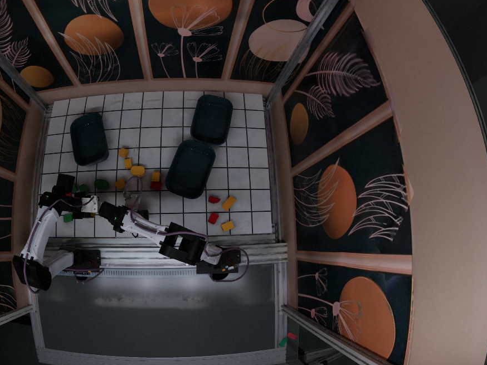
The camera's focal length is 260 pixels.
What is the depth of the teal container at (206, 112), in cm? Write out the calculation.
True span ~ 16.7 cm
Edges: (193, 116), (230, 125)
Span in pixels = sqrt((230 - 193)**2 + (125 - 116)**2) = 38 px
Distance from the camera = focal length * true span / span in pixels = 260 * 16.7 / 38 = 114.3 cm
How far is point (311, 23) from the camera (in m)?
0.698
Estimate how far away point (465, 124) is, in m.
0.285
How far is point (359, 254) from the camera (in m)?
0.626
